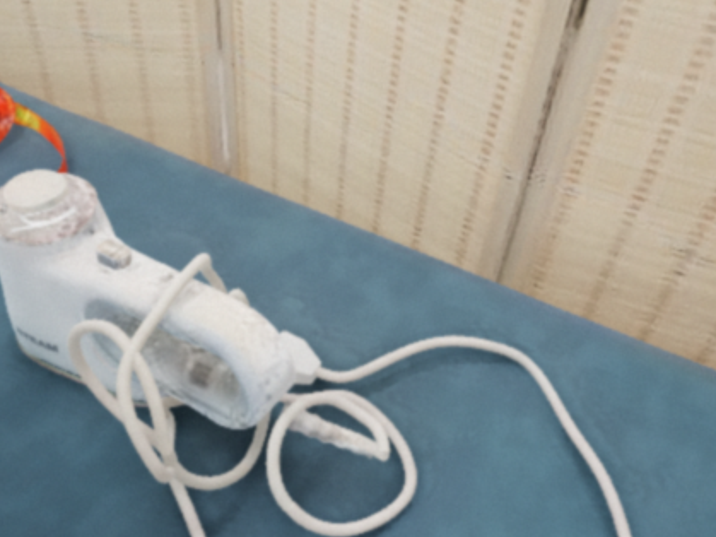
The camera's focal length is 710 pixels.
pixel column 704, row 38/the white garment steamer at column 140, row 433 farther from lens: pixel column 704, row 38
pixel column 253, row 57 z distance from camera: 92.4 centimetres
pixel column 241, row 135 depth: 102.9 centimetres
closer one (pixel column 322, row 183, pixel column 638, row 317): pixel column 638, row 317
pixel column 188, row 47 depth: 95.9 centimetres
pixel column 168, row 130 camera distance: 103.7 centimetres
